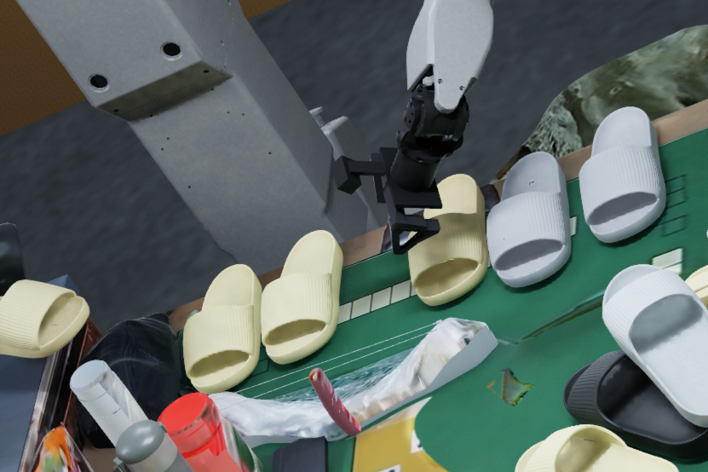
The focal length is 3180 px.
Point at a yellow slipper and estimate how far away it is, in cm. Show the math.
Pixel: (39, 328)
Endpoints: (20, 356), (27, 280)
Span in the image = √((27 − 20)² + (356 − 280)²) = 76 px
Actual span ≈ 10.7 cm
Distance = focal length × actual span / span in the image = 3180 × 10.7 / 76 = 447.7 cm
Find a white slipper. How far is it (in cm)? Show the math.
Pixel: (630, 140)
Endpoints: (579, 181), (660, 167)
Span in the image = √((660 − 579)² + (181 − 167)²) = 82 px
Actual span ≈ 10.9 cm
Distance = focal length × actual span / span in the image = 3180 × 10.9 / 82 = 422.7 cm
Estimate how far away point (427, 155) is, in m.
4.10
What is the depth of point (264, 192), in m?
4.62
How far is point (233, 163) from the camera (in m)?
4.59
